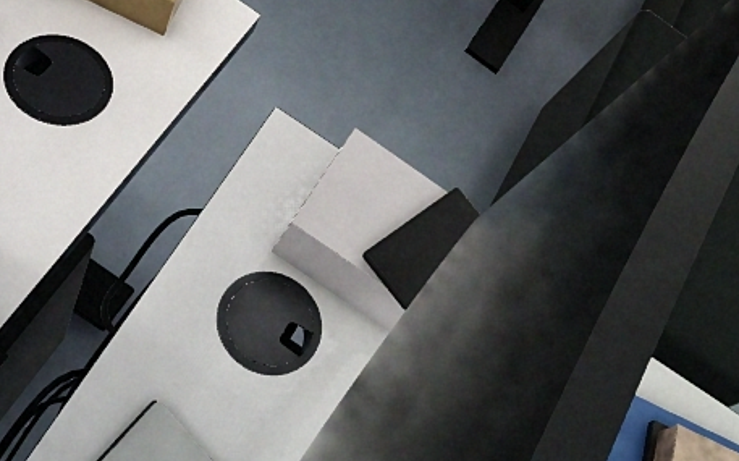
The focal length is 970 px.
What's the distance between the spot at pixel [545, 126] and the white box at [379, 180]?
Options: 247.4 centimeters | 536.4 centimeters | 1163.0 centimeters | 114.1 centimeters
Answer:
114.1 centimeters
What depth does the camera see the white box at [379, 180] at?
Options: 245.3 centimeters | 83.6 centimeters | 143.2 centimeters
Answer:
83.6 centimeters
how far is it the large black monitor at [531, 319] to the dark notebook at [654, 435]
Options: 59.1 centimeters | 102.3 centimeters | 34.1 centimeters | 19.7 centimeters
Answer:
59.1 centimeters
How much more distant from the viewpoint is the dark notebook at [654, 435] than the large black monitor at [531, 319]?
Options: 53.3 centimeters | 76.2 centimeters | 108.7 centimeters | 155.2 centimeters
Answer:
53.3 centimeters
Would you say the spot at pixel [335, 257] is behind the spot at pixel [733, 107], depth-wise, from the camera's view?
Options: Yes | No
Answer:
Yes
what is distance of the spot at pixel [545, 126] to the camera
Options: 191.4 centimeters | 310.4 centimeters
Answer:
191.4 centimeters
